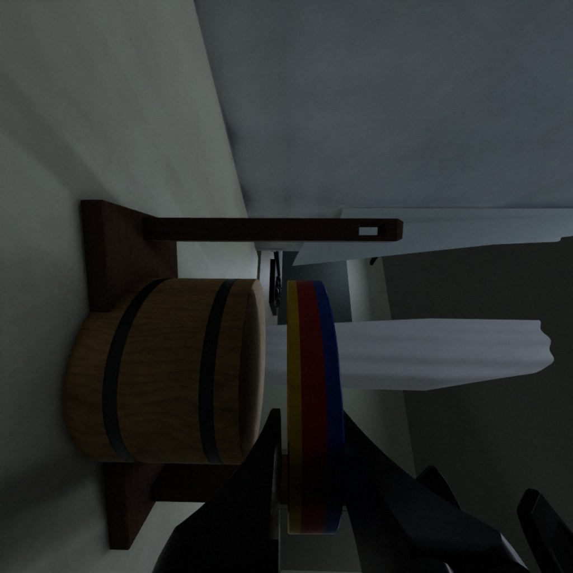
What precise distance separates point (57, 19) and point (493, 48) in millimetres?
497

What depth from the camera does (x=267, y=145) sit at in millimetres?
478

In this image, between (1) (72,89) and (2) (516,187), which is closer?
(1) (72,89)

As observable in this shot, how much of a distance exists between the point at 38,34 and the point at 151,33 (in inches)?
5.34

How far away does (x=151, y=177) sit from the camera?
0.702 ft

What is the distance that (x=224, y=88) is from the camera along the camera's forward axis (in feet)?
1.269

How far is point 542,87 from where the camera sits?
38.1 centimetres

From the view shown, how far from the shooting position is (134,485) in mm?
171

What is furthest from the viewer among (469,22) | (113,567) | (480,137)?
(480,137)

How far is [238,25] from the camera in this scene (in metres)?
0.319

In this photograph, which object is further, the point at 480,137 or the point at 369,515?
the point at 480,137

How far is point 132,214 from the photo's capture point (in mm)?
166

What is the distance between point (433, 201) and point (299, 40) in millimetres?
472

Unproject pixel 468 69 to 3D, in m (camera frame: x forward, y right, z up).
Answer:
(0.360, 0.269, 0.321)

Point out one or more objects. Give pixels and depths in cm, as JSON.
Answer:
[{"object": "big tin", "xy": [313, 512], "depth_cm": 8.9}, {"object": "keg", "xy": [173, 350], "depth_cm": 13.5}]

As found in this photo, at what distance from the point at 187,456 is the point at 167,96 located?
308 millimetres

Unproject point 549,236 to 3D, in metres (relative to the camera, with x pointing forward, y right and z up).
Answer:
(0.731, 0.791, 0.151)

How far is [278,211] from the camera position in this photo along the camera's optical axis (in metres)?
0.669
